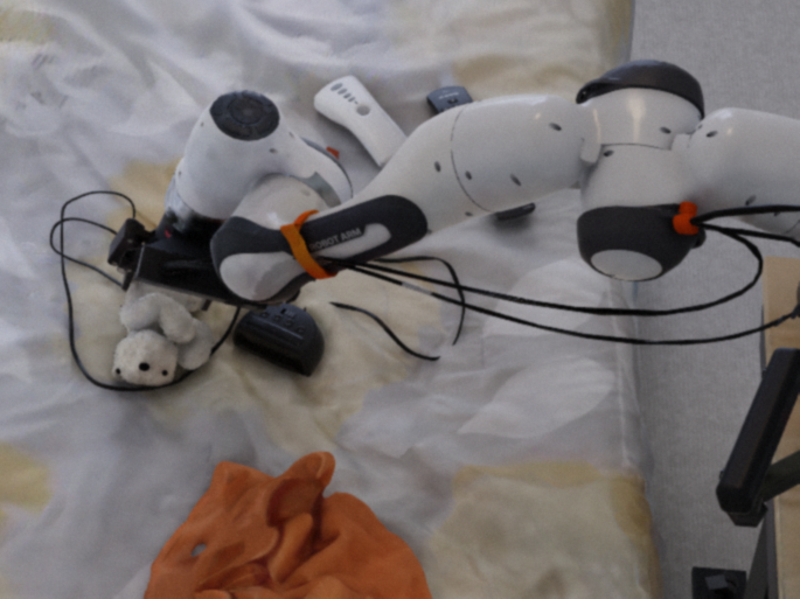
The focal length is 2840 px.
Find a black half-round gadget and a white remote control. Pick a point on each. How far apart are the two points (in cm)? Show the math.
Black half-round gadget: pixel (279, 329), depth ≈ 315.0 cm
White remote control: pixel (374, 123), depth ≈ 335.3 cm
Gap in the image plane ≈ 26.2 cm
Depth gap = 335.3 - 315.0 = 20.3 cm
Total distance = √(gap in the image plane² + depth gap²) = √(26.2² + 20.3²) = 33.1 cm
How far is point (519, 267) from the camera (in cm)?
325.5
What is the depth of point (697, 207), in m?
2.67
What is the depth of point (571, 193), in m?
3.33
